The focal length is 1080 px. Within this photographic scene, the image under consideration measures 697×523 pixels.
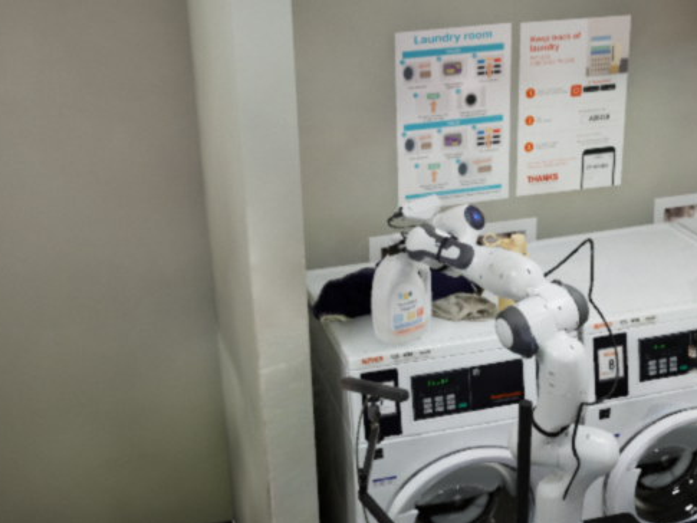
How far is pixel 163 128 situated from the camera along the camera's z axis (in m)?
3.389

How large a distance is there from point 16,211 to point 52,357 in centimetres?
51.4

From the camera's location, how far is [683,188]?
3961 millimetres

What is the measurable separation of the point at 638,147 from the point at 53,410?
7.312 feet

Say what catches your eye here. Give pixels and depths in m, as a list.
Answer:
- grey beige cloth (480, 308): 3.163 m
- white detergent bottle (401, 308): 2.989 m

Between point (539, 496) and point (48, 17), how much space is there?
6.400 ft

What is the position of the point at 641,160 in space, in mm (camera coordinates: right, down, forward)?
(1049, -363, 3872)

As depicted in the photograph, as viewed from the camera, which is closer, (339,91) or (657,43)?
(339,91)

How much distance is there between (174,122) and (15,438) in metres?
1.207

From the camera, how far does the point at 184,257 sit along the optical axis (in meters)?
3.560

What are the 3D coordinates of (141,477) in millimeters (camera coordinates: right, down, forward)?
(-730, 763, 3810)

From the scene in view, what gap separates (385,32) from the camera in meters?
3.463

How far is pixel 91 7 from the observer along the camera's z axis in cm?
320.5

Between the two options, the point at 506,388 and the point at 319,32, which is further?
the point at 319,32

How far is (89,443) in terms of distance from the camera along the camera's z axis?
371.1 cm

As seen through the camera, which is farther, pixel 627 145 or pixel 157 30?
pixel 627 145

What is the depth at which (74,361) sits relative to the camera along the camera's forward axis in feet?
11.776

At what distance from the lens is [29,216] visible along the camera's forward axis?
11.086 feet
